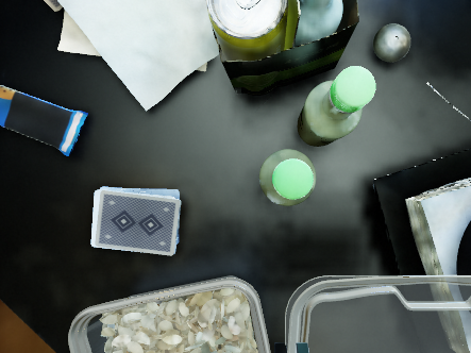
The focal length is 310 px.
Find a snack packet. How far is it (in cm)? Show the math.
Position in the image: (17, 105)
Opposite edges: (31, 138), (43, 101)
Span in the image = sqrt((43 - 31)**2 + (138 - 101)**2) = 39 px
Actual span ~ 4.3 cm
Depth = focal length * actual span / span in the image = 310 * 4.3 / 39 = 34.2 cm
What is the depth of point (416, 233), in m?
0.31
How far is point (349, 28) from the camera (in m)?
0.24
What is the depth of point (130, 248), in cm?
34.5
